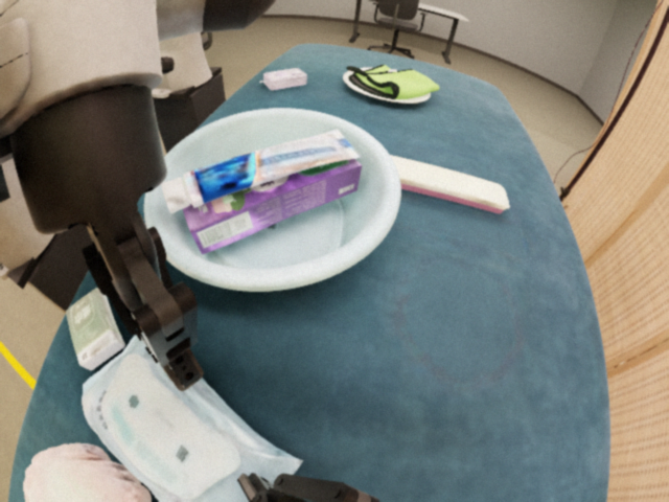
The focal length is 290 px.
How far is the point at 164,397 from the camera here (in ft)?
0.564

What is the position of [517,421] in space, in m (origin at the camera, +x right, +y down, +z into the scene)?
(0.187, 0.174, 0.221)

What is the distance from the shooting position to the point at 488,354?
10.44 inches

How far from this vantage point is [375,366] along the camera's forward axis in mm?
254

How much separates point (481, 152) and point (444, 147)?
8.3 cm

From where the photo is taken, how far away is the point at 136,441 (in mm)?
147

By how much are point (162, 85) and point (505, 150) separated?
77.5 centimetres

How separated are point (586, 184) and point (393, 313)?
1401 mm

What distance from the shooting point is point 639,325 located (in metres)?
0.529

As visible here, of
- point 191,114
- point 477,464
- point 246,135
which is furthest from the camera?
point 191,114

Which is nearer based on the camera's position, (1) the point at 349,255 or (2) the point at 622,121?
(1) the point at 349,255

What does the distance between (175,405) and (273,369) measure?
96mm

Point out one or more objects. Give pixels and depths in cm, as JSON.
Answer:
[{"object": "clear purple box", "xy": [297, 80], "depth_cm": 56.1}, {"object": "long cream bar", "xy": [474, 203], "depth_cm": 38.1}, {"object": "green folded cloth", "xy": [413, 86], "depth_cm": 53.8}]

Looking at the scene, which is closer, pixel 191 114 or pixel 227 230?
pixel 227 230

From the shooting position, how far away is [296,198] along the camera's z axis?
283 millimetres

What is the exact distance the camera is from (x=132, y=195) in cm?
9.4

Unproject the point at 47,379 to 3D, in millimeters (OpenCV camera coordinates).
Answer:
(-322, 144, 192)

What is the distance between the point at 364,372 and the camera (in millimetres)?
250
